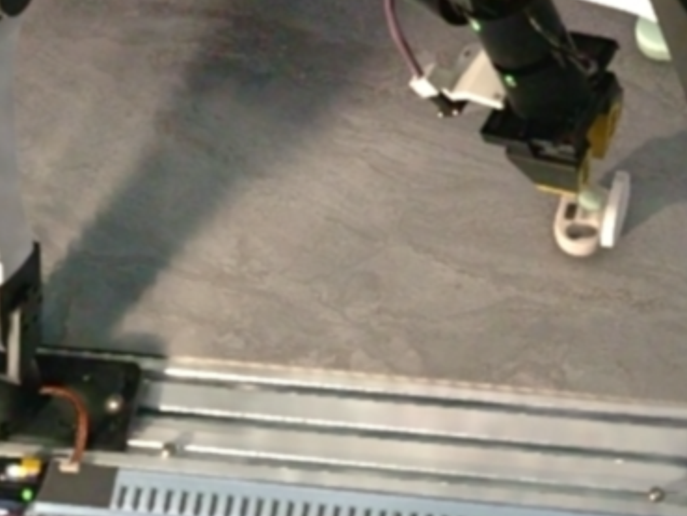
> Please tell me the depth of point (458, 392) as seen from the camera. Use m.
1.42 m
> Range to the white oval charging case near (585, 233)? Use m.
1.47 m
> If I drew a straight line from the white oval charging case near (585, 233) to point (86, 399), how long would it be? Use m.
0.39 m
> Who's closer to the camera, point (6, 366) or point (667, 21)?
Point (667, 21)
